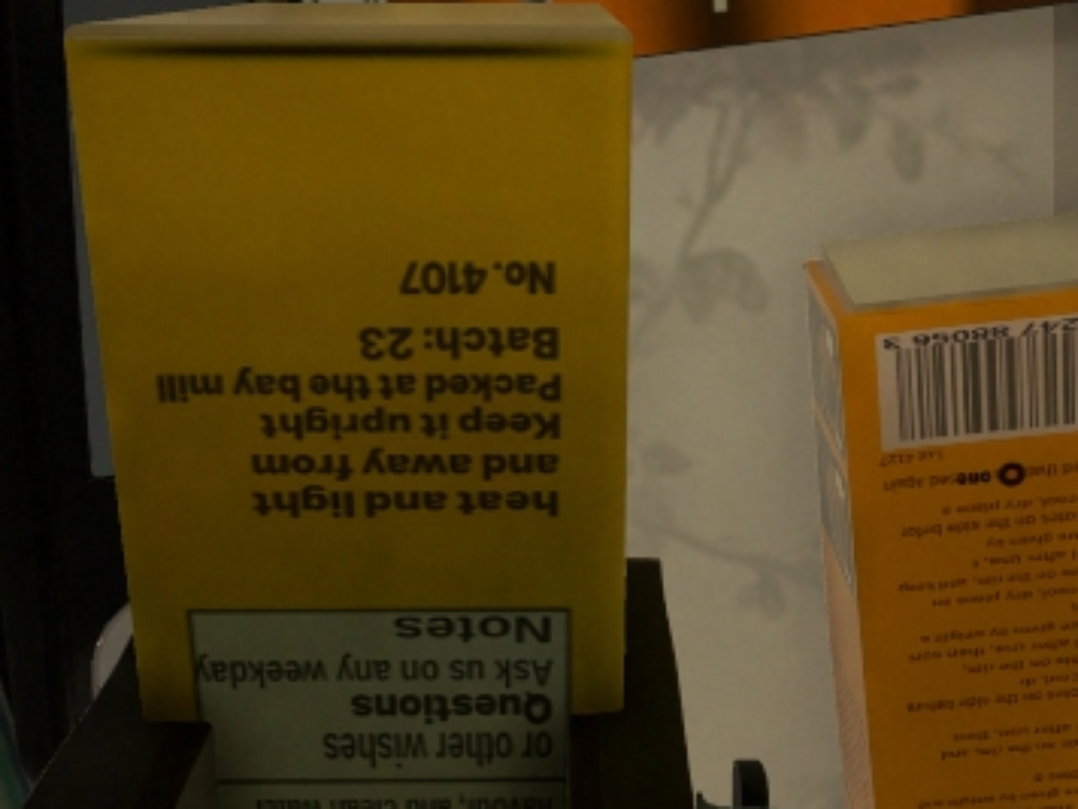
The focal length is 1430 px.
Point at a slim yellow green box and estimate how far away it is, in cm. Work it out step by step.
Location: (334, 456)
Endpoints: (121, 521), (626, 521)
Apparent size = 626 - 121 = 505 px
Physical size ≈ 2.6 cm
Distance = focal length × physical size / apparent size = 1430 × 2.6 / 505 = 7.4 cm
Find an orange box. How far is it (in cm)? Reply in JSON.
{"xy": [982, 592], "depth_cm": 22.3}
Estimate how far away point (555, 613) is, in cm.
7.5
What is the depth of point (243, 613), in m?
0.075
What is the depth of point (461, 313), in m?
0.069
